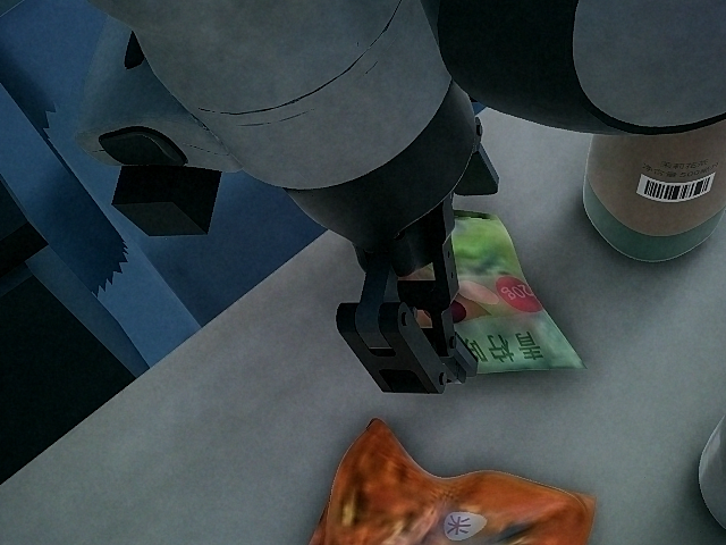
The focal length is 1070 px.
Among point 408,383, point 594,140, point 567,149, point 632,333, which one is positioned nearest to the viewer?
point 408,383

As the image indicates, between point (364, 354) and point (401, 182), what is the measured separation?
3.04 inches

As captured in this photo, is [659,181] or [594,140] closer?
[659,181]

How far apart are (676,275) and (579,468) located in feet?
0.344

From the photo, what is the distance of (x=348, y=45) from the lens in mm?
295

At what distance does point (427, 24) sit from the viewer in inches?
12.62

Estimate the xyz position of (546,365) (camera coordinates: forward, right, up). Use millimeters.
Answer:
(479, 82, -41)

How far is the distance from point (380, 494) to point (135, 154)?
18.4cm

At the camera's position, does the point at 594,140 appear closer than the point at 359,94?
No

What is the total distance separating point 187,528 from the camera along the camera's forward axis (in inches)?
19.13

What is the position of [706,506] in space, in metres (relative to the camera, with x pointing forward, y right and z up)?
(0.463, 0.148, -0.101)

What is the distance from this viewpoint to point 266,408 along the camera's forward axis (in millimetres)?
504

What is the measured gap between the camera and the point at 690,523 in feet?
1.514

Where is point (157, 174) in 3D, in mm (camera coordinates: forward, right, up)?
(374, -72, 34)

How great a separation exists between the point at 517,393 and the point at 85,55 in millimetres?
423

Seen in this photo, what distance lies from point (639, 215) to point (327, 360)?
159 millimetres

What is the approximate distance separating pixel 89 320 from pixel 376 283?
0.327 metres

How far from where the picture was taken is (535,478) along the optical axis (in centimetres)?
47.7

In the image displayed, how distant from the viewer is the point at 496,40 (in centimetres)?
20.2

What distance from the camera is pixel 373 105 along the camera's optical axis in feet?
1.036

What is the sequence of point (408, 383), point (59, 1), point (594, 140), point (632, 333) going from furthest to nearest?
point (59, 1)
point (632, 333)
point (594, 140)
point (408, 383)

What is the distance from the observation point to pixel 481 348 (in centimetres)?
48.3
